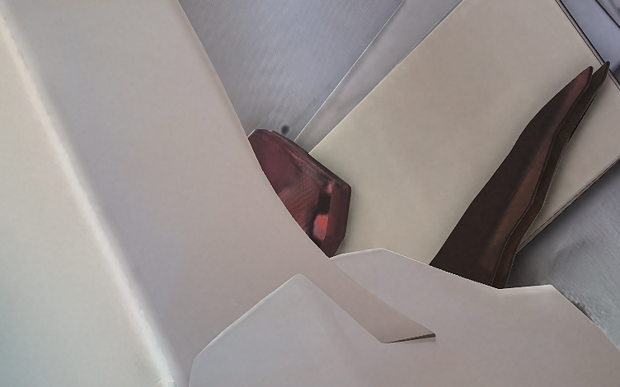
The front-to-back separation from the surface at column 211, row 272 back to the surface at column 524, row 339 is 84 millimetres.
Measured from the camera, the surface at column 331, row 206 is 571 millimetres away.
From where the picture was taken, the surface at column 199, row 294 is about 367 millimetres away.
